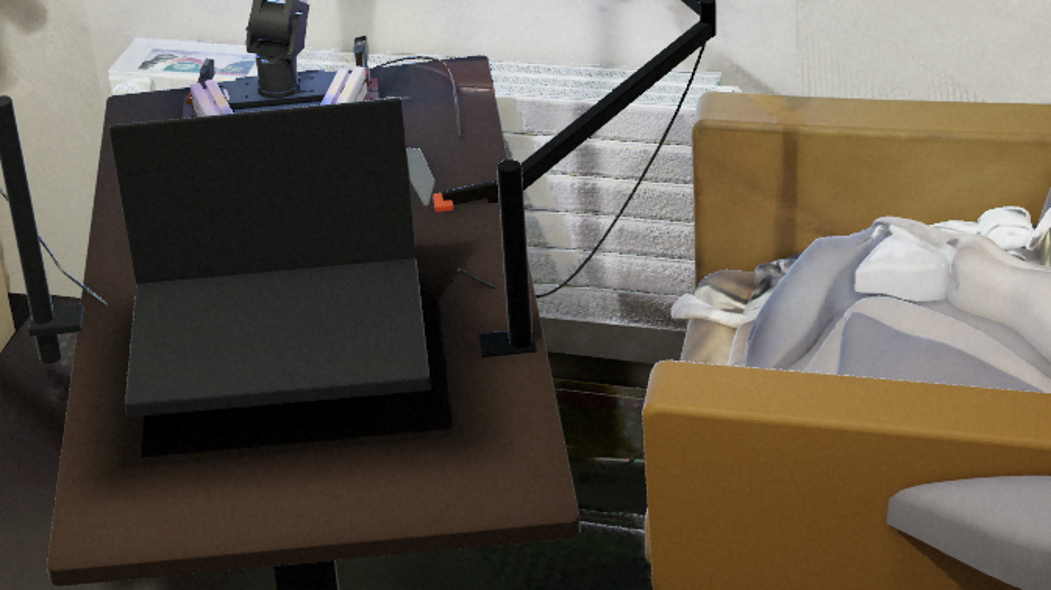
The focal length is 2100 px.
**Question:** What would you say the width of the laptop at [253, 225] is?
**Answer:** The laptop at [253, 225]: about 0.36 metres.

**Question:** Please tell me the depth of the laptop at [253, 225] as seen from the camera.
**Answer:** The laptop at [253, 225] sits about 2.64 metres away.

